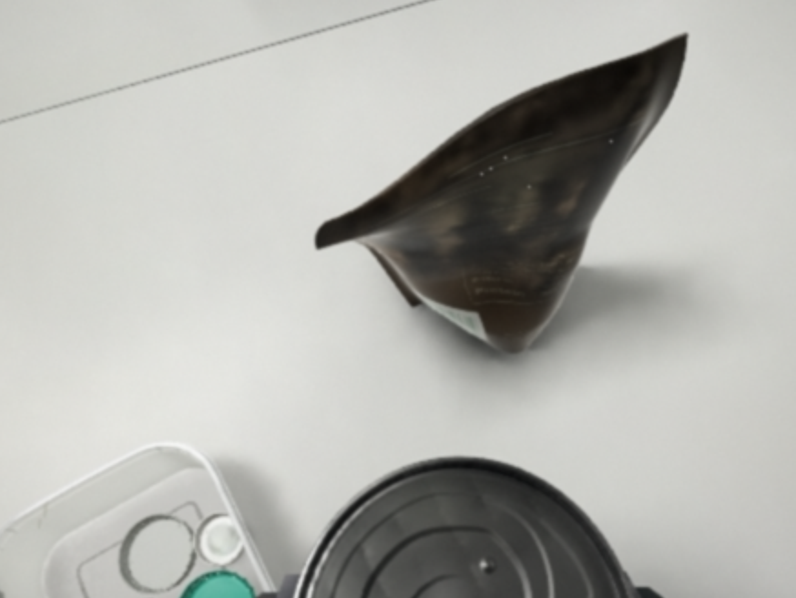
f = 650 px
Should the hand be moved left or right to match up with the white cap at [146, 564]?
left
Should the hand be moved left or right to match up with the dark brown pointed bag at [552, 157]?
right
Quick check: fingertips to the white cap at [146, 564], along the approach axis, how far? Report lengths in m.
0.171 metres
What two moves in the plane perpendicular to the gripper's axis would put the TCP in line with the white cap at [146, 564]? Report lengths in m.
left by 0.158 metres, down by 0.087 metres
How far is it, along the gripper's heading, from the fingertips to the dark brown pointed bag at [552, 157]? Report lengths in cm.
9.8 centimetres
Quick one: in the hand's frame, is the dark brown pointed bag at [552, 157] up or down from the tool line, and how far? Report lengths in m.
up by 0.124 metres
